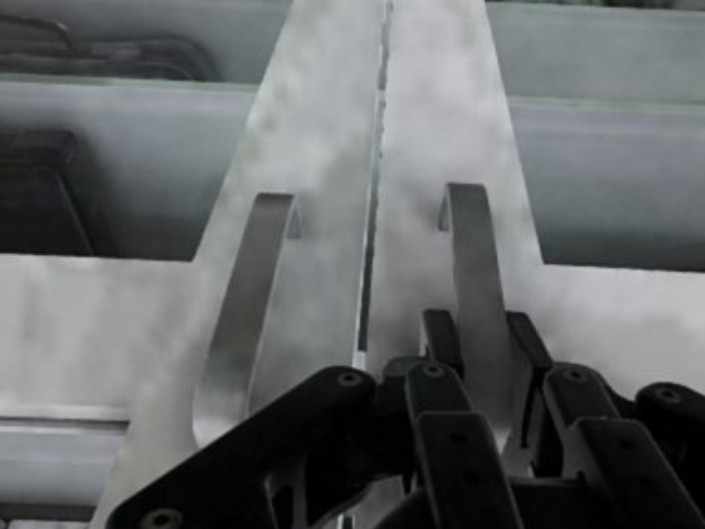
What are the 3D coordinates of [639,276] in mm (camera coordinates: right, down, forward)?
(105, 4, 203)

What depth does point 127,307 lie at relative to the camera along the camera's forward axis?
0.202 m

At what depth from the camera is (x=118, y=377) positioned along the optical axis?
182mm

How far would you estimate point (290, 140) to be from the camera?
278 millimetres

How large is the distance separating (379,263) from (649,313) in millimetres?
95

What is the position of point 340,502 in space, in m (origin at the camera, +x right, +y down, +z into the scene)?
(-0.002, 0.049, 0.117)

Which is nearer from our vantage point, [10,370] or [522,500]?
[522,500]

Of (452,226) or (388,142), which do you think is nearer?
(452,226)

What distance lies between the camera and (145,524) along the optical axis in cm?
8.1

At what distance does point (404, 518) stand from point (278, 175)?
0.637 feet

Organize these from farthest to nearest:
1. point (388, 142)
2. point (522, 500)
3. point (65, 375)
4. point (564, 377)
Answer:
point (388, 142) > point (65, 375) > point (564, 377) > point (522, 500)

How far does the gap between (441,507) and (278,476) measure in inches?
1.21

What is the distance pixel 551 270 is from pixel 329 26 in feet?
0.801

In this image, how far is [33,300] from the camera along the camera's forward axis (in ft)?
0.674

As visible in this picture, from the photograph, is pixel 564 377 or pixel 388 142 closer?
pixel 564 377

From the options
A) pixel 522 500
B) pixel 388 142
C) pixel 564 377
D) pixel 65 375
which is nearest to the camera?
pixel 522 500

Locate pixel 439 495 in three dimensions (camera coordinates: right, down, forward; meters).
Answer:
(0.013, 0.033, 0.081)

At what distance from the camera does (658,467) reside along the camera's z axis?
87 millimetres

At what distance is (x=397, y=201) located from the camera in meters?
0.234

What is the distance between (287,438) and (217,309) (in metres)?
0.108

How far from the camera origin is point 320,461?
128 millimetres

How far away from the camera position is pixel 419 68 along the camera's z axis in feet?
1.047

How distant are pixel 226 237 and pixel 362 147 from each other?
84mm
